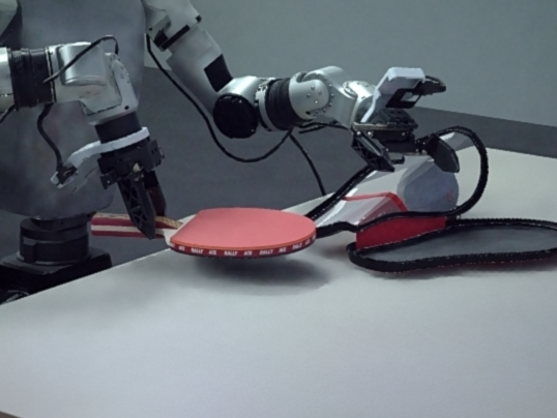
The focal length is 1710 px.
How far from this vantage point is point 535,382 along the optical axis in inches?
60.98

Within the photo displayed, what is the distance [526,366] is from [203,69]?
755 millimetres

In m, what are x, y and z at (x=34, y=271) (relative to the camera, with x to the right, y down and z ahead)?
(-0.302, 0.078, 2.120)

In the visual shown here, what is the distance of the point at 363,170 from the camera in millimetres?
2119

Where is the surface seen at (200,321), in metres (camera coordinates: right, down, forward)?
(-0.078, 0.112, 1.702)

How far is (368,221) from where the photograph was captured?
1941mm

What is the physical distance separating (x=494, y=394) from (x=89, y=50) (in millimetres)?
579

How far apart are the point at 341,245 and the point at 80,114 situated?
1.162 ft

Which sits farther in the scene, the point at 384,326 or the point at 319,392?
the point at 384,326

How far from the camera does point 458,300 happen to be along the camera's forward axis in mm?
1782

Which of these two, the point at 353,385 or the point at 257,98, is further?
the point at 257,98

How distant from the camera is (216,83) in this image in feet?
7.21

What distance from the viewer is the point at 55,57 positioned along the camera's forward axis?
1.80 metres

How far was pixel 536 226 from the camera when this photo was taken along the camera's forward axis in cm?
203.2

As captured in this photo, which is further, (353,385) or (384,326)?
(384,326)

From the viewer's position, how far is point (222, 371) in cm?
156.1

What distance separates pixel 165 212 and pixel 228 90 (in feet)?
1.05

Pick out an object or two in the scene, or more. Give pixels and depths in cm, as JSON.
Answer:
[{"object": "table tennis paddle", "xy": [298, 233], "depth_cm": 184.7}]
